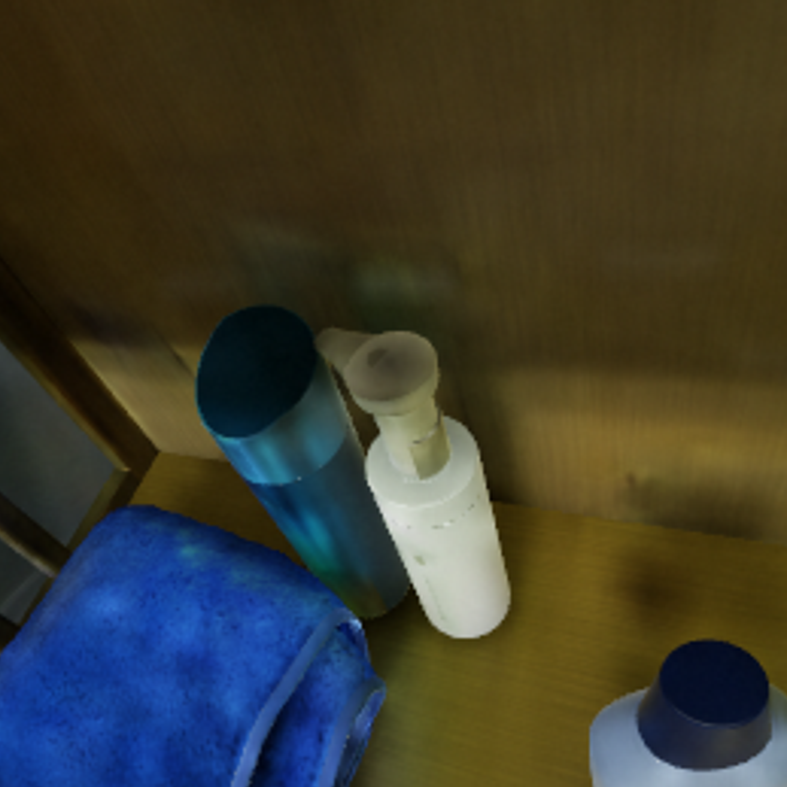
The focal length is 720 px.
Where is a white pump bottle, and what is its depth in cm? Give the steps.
Pixel: (457, 600)
Endpoints: (395, 543), (492, 519)
Span in pixels = sqrt((492 - 395)^2 + (543 - 519)^2) = 100 px
Real span ≈ 4.2 cm
Depth = focal length * real span / span in pixels = 720 * 4.2 / 100 = 30.2 cm
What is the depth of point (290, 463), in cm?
27.2
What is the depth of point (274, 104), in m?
0.245
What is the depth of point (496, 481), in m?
0.388
